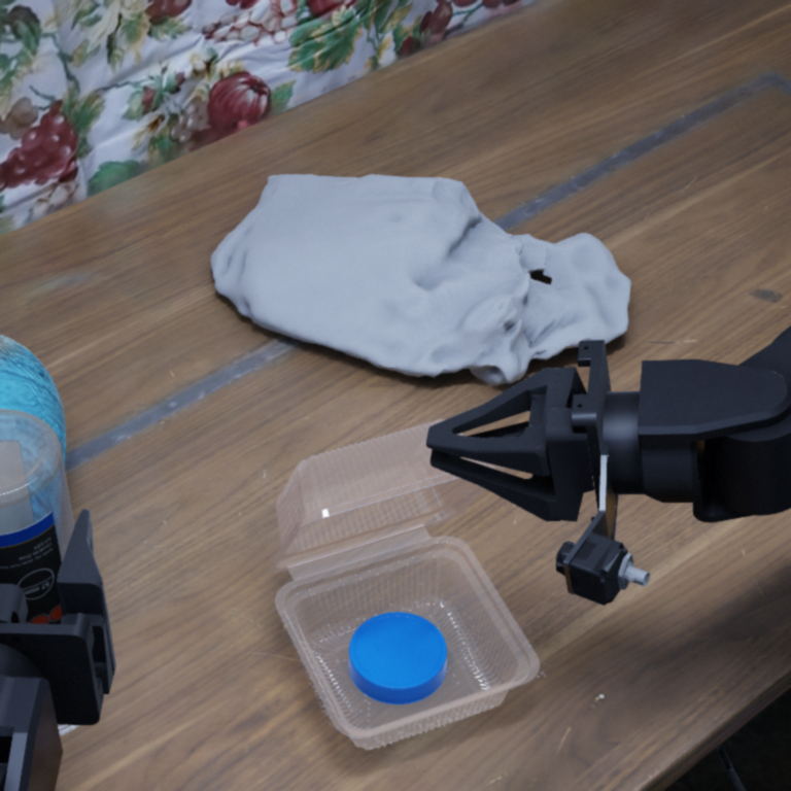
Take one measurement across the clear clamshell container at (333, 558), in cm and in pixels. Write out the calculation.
True size ≈ 18.7 cm
Edges: (347, 447), (436, 726)
Apparent size = √((436 - 347)² + (726 - 447)²) = 293 px
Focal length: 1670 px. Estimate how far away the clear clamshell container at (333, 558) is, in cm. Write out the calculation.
Distance = focal length · true size / apparent size = 1670 · 18.7 / 293 = 106.6 cm
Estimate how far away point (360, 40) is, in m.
1.597
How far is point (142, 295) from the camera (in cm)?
136.6
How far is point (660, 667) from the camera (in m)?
1.088
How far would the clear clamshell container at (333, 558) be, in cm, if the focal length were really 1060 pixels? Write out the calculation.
Distance = focal length · true size / apparent size = 1060 · 18.7 / 293 = 67.7 cm
